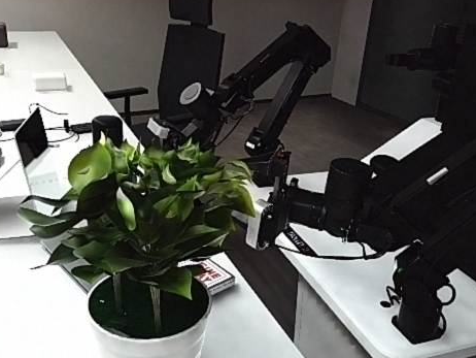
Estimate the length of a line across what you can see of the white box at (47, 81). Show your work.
Physical span: about 13.4 cm
Edges: (33, 82), (66, 81)
Span in the image = sqrt((66 - 33)^2 + (82 - 81)^2) = 33 px
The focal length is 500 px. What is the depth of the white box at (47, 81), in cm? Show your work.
Distance from the camera = focal length * physical span / span in the image = 500 * 13.4 / 33 = 203.0 cm
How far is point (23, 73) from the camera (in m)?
2.381
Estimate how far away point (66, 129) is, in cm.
161.2
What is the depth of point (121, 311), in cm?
61.1
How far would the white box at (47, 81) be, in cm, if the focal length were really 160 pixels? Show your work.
Distance from the camera = focal length * physical span / span in the image = 160 * 13.4 / 33 = 65.0 cm
